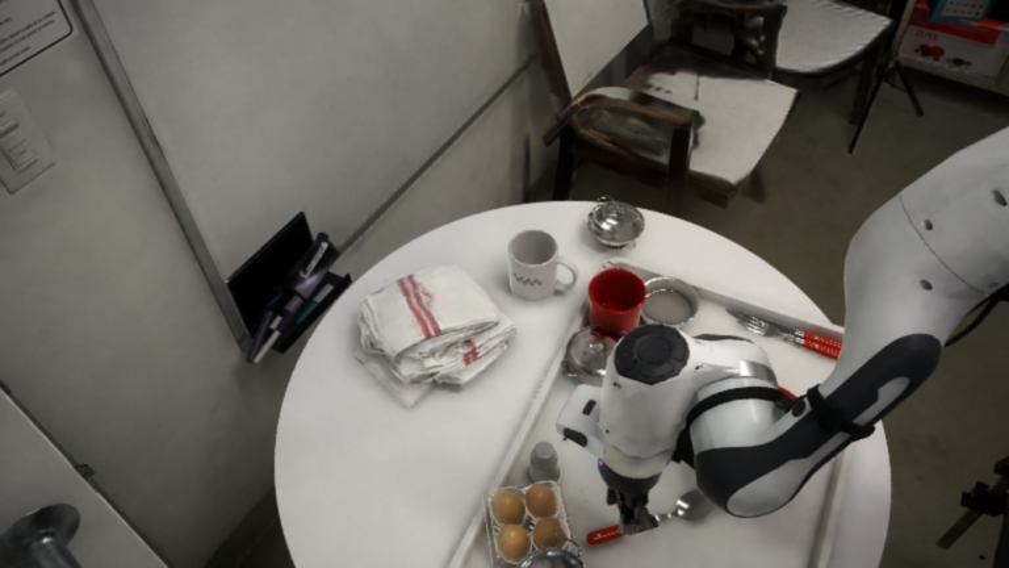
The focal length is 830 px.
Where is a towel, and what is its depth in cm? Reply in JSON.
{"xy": [446, 320], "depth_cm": 126.9}
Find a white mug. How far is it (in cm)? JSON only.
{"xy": [540, 266], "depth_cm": 131.9}
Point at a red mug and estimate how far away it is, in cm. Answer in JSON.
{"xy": [615, 288], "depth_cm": 135.2}
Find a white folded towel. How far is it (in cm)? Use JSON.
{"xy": [398, 372], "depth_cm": 126.3}
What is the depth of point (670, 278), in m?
1.376
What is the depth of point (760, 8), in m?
2.148
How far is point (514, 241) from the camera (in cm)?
136.3
